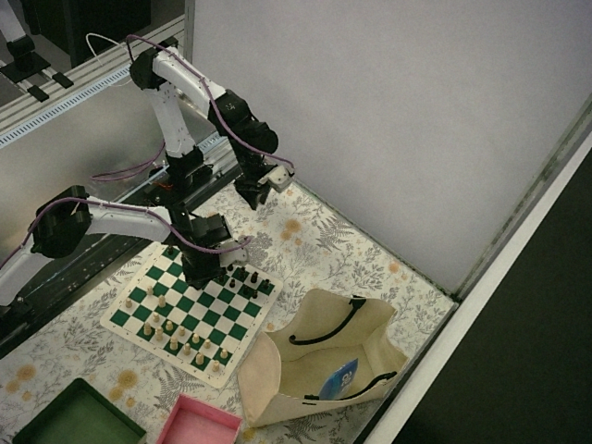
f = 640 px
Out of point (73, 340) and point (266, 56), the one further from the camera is point (266, 56).
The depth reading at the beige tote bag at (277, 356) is 129 cm.
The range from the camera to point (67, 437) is 137 cm.
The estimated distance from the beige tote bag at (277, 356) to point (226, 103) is 57 cm.
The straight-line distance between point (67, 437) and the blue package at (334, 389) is 58 cm.
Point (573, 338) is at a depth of 266 cm.
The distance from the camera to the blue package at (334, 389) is 143 cm.
